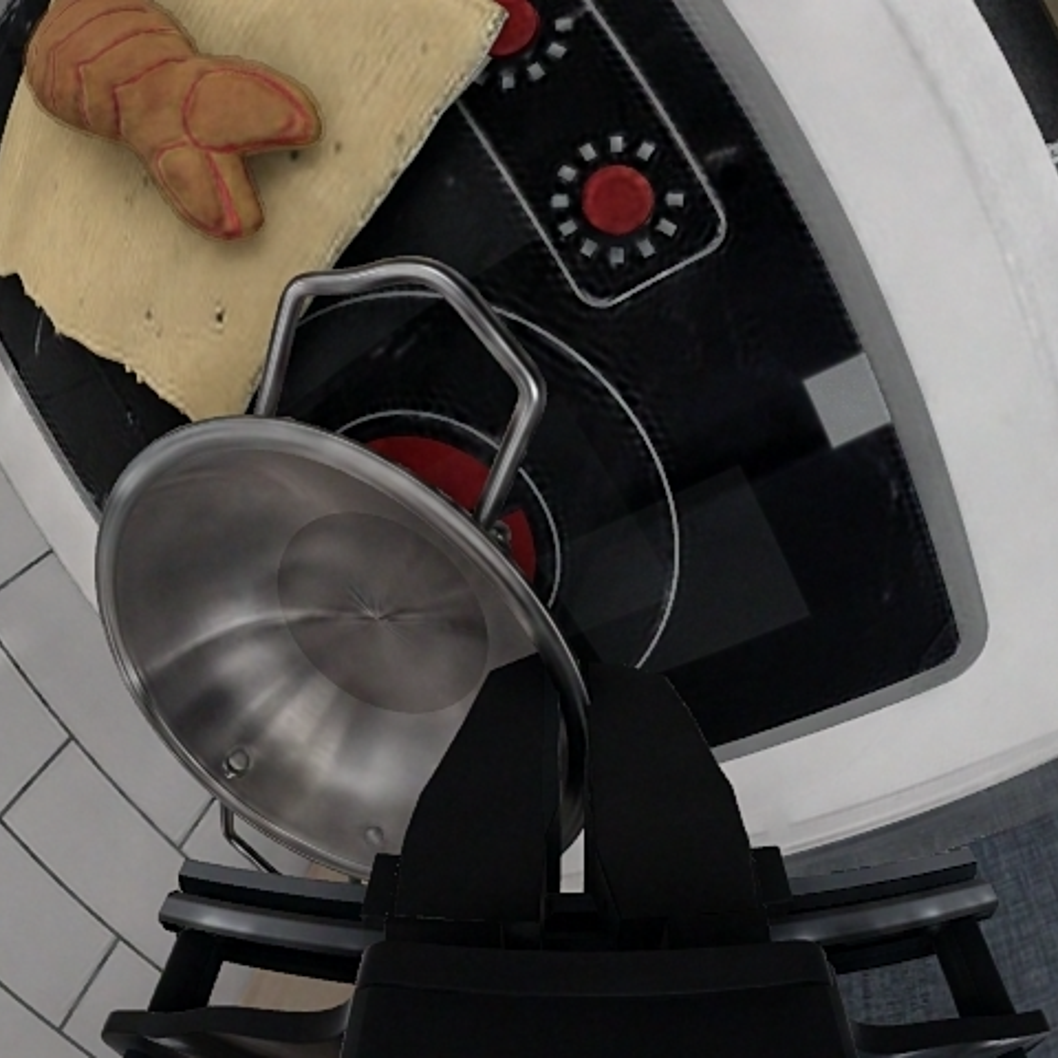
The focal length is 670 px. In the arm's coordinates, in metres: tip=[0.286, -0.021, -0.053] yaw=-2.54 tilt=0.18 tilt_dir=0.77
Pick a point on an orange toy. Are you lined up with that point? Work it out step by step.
Orange toy: pixel (195, 100)
Going straight down, the gripper lands at: (604, 591)
Gap right in the image ≈ -0.070 m
Gap up in the image ≈ 0.100 m
Image right, in the arm's axes = (cos(yaw), sin(yaw)) = (cos(-2.54), sin(-2.54)) = (-0.824, -0.566)
Image up, in the arm's axes = (-sin(yaw), cos(yaw)) = (0.566, -0.824)
Move = gap right * image right + gap up * image up = -0.070 * (-0.824, -0.566) + 0.100 * (0.566, -0.824) = (0.114, -0.043) m
Target = tip + move = (0.286, -0.021) + (0.114, -0.043) = (0.400, -0.064) m
Length of the move = sqrt(0.114^2 + (-0.043)^2) = 0.122 m
Lined up (within 0.02 m)? 0.122 >= 0.02, so no
